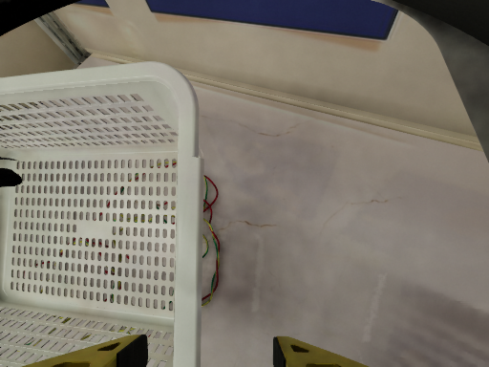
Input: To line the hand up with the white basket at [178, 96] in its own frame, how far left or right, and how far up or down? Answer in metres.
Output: 0.028 metres left and 0.115 metres up.
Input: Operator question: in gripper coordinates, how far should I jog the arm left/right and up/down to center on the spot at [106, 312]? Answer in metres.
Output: 0.149 metres left and 0.102 metres down.
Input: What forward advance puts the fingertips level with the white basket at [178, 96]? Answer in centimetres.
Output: 5.8 centimetres.
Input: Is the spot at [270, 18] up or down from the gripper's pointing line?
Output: Up.
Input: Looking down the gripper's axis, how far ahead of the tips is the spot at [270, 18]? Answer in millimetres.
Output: 262 millimetres.
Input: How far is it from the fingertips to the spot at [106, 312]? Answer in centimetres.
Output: 23.8 centimetres.
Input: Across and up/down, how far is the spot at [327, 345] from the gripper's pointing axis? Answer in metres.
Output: 0.110 metres right and 0.140 metres down.
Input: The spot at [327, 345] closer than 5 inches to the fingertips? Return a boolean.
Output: False
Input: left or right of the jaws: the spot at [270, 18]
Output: Right.
